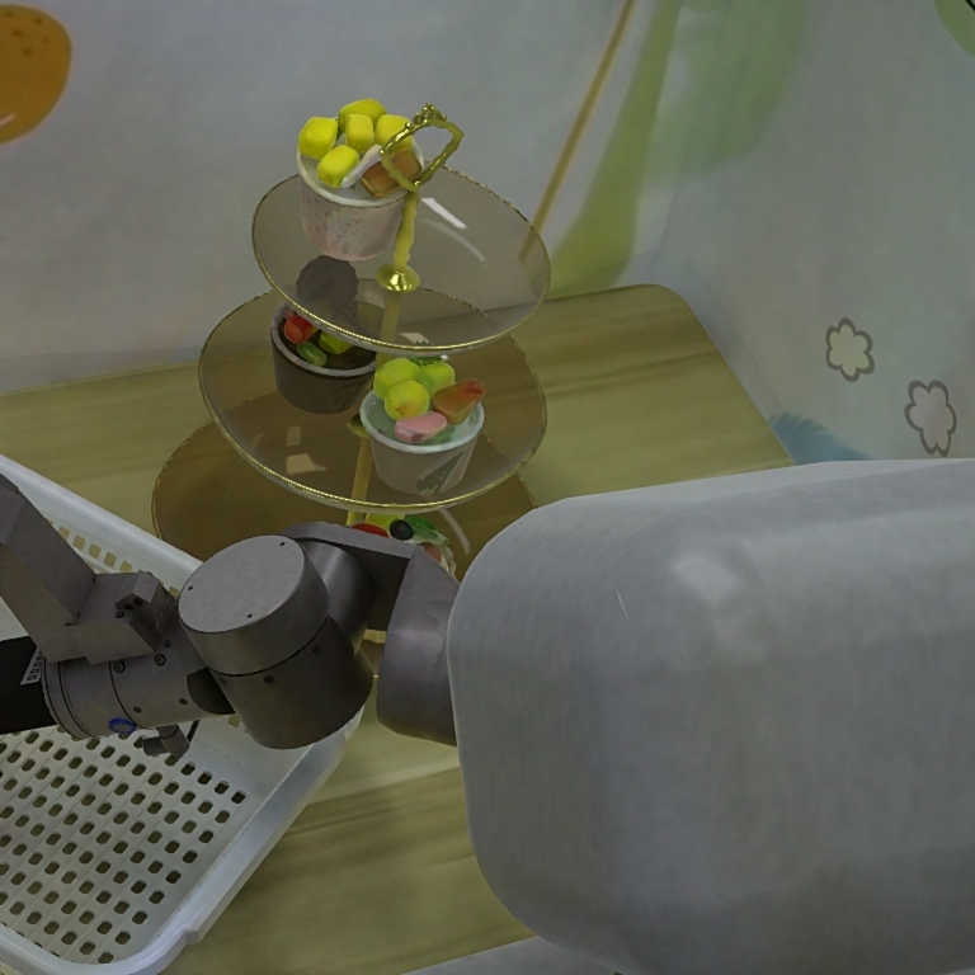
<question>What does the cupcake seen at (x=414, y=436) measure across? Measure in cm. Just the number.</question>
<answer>7</answer>
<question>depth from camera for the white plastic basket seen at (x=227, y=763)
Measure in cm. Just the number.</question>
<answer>138</answer>
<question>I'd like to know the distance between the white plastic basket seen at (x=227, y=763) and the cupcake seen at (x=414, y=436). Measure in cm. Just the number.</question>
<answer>20</answer>
